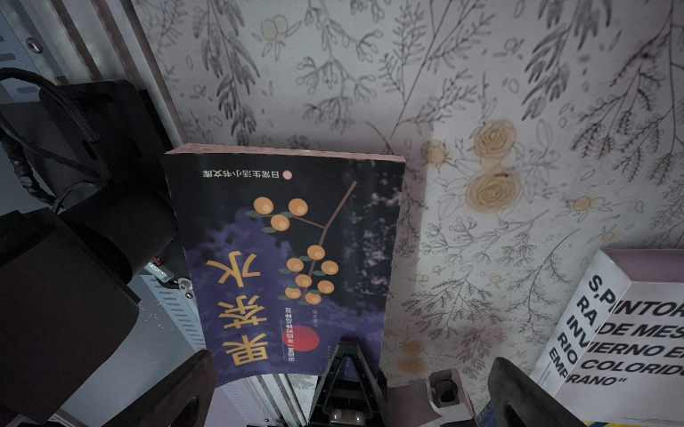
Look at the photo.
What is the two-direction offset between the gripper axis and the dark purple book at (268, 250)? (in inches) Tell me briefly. You'd move 2.3 inches to the left and 0.8 inches down.
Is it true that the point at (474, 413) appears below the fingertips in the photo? Yes.
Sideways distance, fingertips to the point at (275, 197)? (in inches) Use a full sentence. In the left-right direction, the point at (275, 197) is displaced from the claw by 1.9 inches to the left.
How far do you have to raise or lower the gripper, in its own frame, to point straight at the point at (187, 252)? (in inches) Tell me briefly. Shift 0.6 inches down.
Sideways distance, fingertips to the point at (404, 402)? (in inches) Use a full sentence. In the left-right direction, the point at (404, 402) is displaced from the claw by 2.1 inches to the right.
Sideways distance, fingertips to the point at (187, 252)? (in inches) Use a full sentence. In the left-right direction, the point at (187, 252) is displaced from the claw by 4.3 inches to the left.
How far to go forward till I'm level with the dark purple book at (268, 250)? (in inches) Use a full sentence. The along-axis distance from the fingertips to the dark purple book at (268, 250) works out to 4.0 inches.
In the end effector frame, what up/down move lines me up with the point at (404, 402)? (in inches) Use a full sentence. Relative to where the jaws point in the wrist view, the point at (404, 402) is 7.4 inches down.
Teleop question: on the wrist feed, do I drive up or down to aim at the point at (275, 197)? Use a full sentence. To face the point at (275, 197) head-on, the arm should shift in its camera frame up.
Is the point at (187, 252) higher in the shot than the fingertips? Yes.
